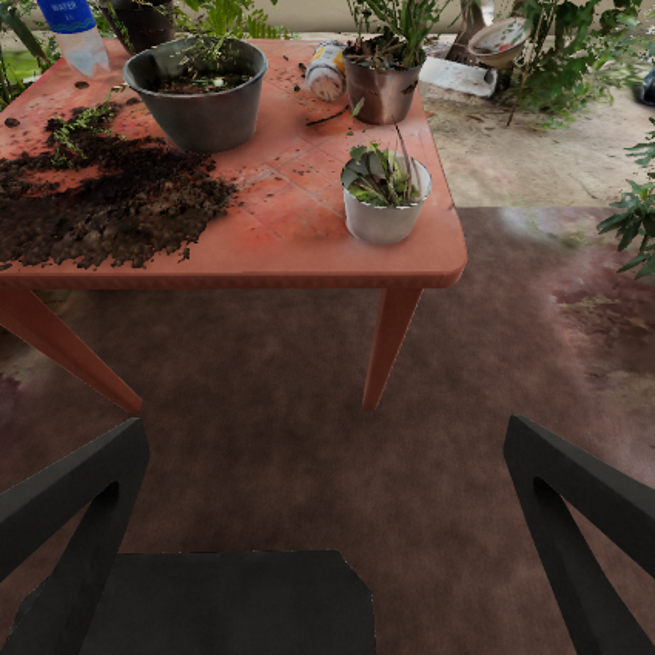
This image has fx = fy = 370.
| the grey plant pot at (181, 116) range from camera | 20.2 inches |
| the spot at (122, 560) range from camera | 29.9 inches |
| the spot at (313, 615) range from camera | 28.5 inches |
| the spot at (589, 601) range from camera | 3.3 inches |
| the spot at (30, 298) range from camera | 26.4 inches |
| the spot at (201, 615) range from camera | 28.5 inches |
